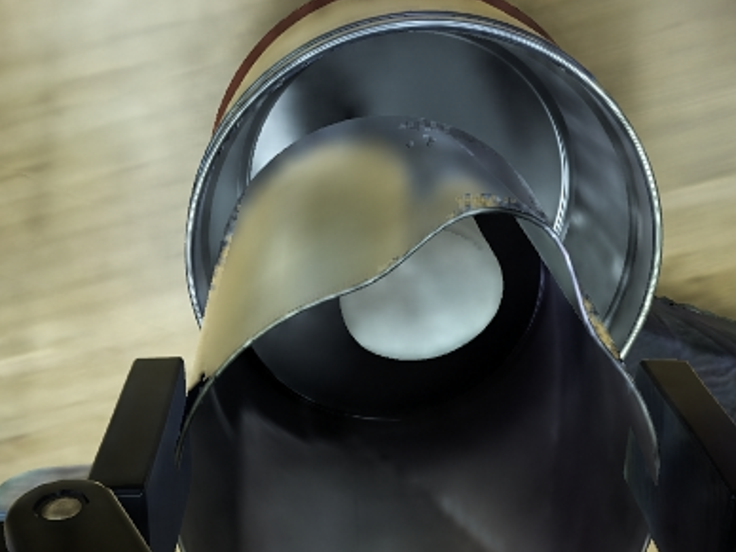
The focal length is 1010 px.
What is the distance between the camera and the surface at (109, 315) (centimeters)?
around 33.8 cm
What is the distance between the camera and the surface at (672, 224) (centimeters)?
around 33.3 cm
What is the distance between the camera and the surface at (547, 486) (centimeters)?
around 18.4 cm
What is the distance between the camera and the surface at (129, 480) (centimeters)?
around 11.6 cm
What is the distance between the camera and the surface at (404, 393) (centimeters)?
around 23.0 cm
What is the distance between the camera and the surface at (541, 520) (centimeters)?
around 17.8 cm
